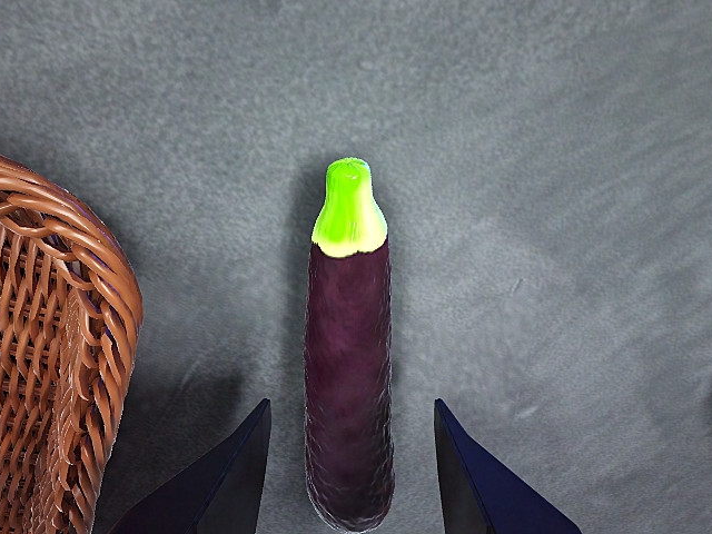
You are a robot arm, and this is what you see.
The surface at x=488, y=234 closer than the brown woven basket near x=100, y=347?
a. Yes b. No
b. No
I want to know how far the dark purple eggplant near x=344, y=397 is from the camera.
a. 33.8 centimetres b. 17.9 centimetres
b. 17.9 centimetres
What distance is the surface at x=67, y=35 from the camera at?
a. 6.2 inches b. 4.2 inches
a. 6.2 inches
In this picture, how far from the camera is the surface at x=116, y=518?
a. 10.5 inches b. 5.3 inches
a. 10.5 inches
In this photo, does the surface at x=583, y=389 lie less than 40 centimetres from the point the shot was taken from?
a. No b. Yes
b. Yes
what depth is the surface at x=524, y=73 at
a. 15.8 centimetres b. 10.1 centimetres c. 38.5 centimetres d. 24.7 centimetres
a. 15.8 centimetres
